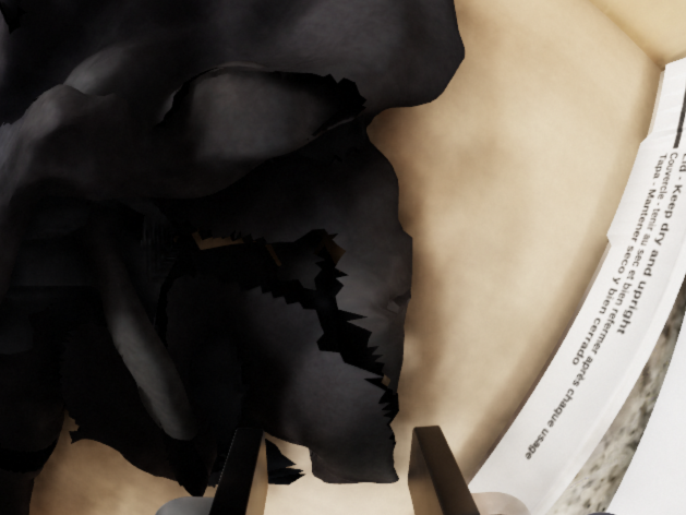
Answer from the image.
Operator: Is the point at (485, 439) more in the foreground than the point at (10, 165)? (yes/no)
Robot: No
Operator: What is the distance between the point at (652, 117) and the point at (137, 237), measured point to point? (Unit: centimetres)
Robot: 17.4
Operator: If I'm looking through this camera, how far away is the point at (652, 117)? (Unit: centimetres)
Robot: 11.7
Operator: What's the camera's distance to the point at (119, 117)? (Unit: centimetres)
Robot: 6.1
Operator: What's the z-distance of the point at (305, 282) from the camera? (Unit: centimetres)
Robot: 10.6
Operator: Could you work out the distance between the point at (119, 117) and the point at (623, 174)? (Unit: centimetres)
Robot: 14.8
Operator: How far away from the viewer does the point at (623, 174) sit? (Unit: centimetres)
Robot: 11.8
